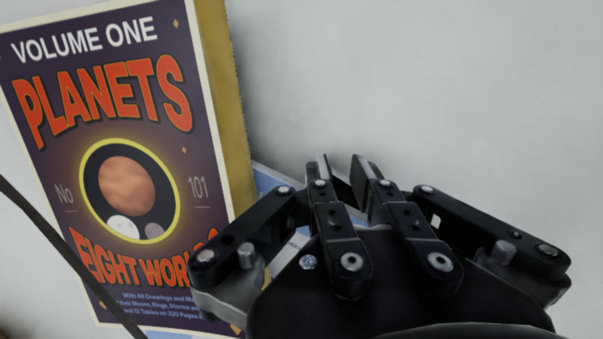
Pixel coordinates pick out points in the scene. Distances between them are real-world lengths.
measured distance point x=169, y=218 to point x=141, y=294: 2.6 inches
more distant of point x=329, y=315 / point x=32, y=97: point x=32, y=97
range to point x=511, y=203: 7.4 inches
